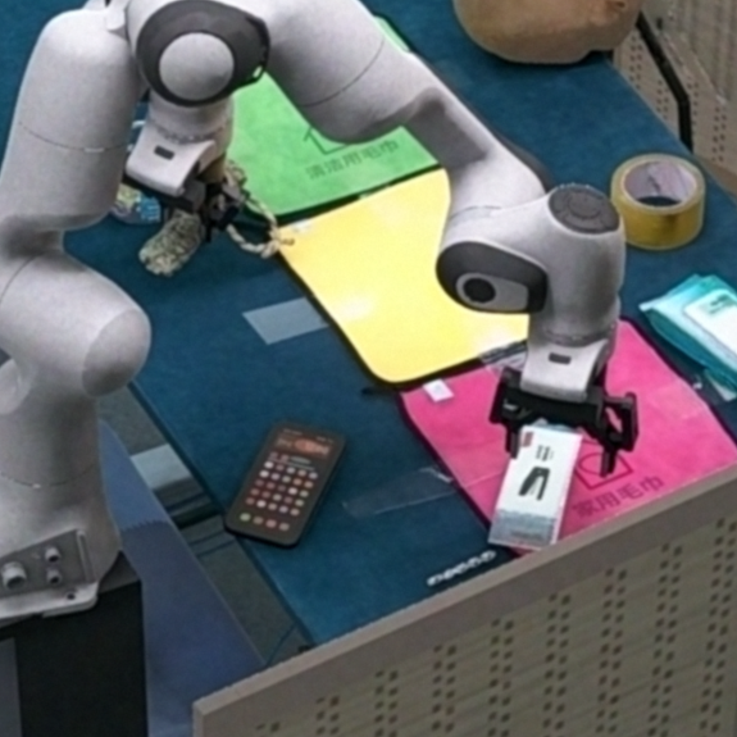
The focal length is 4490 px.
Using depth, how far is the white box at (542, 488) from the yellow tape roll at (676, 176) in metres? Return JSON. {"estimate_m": 0.53}
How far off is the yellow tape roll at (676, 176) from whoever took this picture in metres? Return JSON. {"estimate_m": 4.90}
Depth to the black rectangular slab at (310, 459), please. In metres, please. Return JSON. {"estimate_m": 4.61}
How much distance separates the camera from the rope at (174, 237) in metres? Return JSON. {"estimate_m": 4.76}
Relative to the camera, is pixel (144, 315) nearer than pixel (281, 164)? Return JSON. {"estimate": true}
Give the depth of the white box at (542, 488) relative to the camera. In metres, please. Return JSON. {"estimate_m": 4.53}
